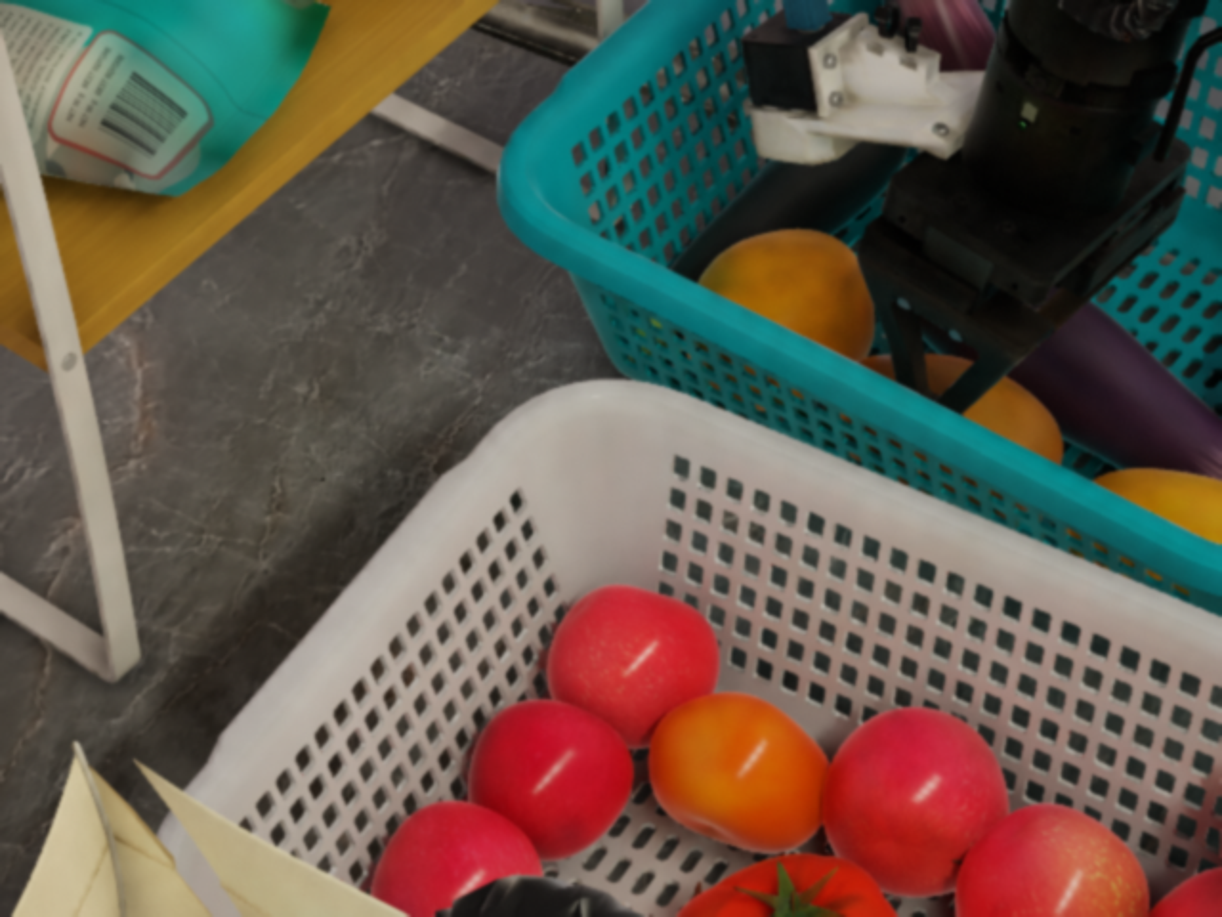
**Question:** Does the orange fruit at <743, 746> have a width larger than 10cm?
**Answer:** No

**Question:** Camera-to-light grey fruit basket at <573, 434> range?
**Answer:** Approximately 103.9cm

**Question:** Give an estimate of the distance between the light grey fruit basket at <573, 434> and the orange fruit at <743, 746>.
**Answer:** Approximately 12.3cm

